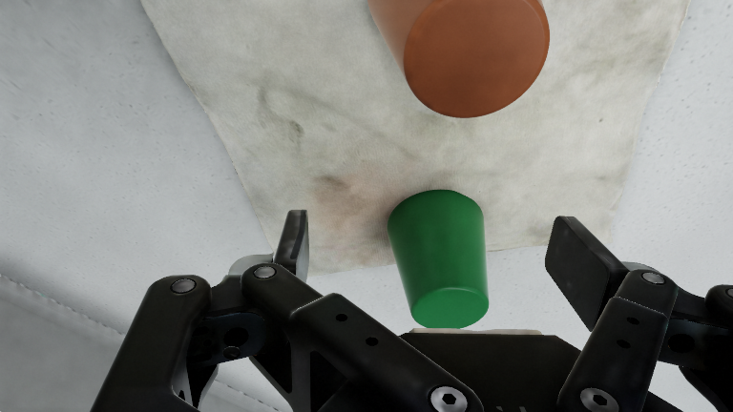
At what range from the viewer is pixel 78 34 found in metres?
0.261

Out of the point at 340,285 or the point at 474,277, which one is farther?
the point at 340,285

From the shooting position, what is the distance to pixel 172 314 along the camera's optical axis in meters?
0.098

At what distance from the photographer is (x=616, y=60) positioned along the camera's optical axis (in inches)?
10.84

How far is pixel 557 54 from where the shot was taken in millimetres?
271

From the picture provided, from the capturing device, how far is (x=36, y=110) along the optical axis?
0.966 feet

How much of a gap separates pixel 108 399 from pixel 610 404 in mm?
83

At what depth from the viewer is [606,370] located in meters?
0.082

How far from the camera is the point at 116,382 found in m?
0.080

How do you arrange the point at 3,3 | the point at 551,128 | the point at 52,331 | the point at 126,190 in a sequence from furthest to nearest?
1. the point at 52,331
2. the point at 126,190
3. the point at 551,128
4. the point at 3,3

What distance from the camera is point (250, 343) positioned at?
114 mm

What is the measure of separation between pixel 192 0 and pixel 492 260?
311 millimetres

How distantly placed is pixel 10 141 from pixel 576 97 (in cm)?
37.8

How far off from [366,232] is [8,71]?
0.857ft

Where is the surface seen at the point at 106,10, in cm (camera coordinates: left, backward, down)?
(14.4, -25.2, -10.8)

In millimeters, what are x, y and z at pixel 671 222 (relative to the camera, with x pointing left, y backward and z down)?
(-255, -382, 14)

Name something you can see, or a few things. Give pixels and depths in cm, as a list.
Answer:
- green cup [454, 246]: 31.2 cm

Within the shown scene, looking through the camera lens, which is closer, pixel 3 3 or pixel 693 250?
pixel 3 3
